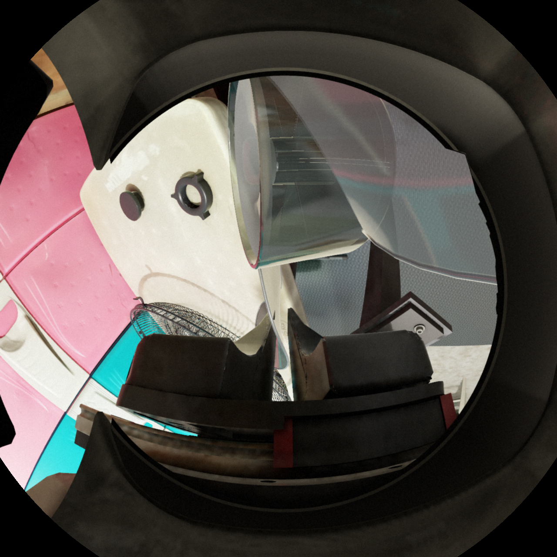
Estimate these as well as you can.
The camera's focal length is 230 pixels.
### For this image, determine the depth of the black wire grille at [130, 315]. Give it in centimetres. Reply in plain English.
The camera is separated from the black wire grille at [130, 315] by 45.3 centimeters.

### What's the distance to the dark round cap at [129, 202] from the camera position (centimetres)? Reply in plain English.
The dark round cap at [129, 202] is at a depth of 28.9 centimeters.

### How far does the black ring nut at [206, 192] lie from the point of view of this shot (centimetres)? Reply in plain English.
The z-distance from the camera to the black ring nut at [206, 192] is 24.3 centimeters.

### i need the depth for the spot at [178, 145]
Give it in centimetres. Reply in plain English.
The camera depth at the spot at [178, 145] is 22.2 centimeters.

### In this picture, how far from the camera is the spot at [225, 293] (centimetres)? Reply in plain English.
In this image, the depth of the spot at [225, 293] is roughly 37.7 centimeters.

